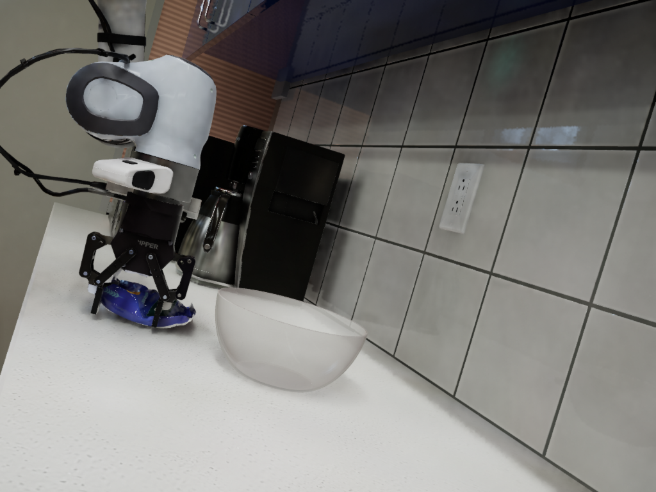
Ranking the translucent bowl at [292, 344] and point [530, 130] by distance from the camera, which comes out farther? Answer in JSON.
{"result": "point [530, 130]"}
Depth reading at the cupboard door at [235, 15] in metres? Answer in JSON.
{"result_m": 1.38}
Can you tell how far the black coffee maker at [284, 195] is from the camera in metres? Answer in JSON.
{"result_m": 1.38}
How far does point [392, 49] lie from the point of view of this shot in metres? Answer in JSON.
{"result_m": 1.44}
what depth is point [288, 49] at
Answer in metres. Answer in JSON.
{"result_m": 1.72}
